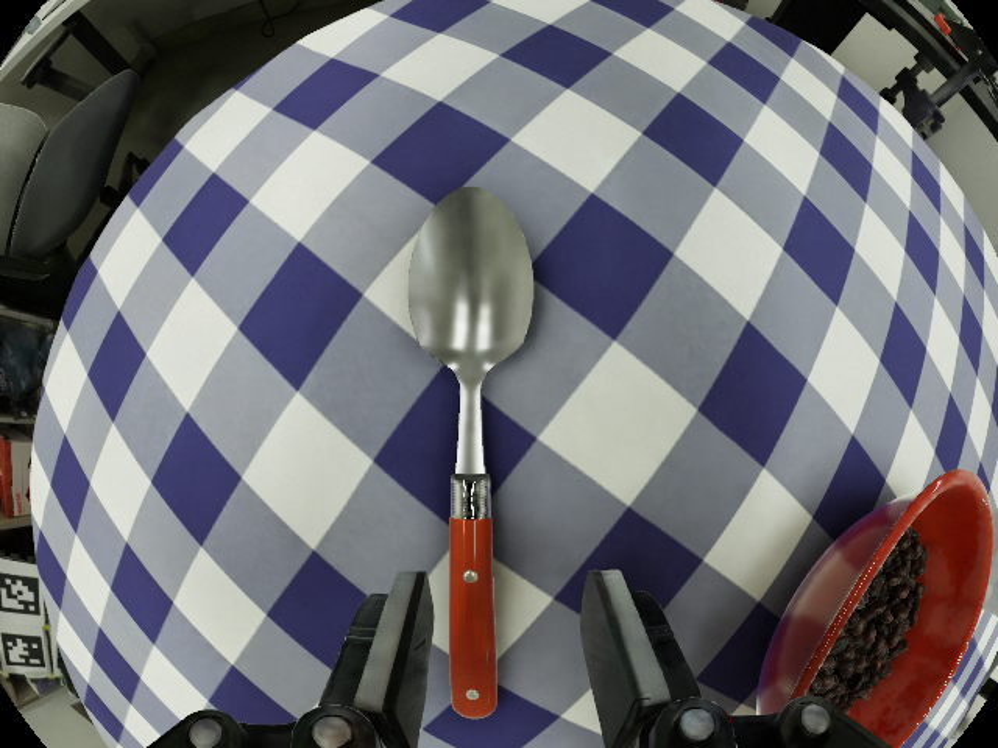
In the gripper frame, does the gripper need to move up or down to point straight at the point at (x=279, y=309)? up
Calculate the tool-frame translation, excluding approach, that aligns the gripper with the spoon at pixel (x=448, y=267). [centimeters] left: 1.9 cm / up: 7.4 cm
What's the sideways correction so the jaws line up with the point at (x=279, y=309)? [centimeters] left: 8.8 cm
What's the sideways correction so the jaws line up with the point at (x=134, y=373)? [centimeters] left: 17.7 cm
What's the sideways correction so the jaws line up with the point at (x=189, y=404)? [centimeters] left: 13.4 cm
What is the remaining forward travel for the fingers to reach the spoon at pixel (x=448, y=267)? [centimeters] 6.9 cm
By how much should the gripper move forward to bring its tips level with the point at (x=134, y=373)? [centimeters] 6.6 cm
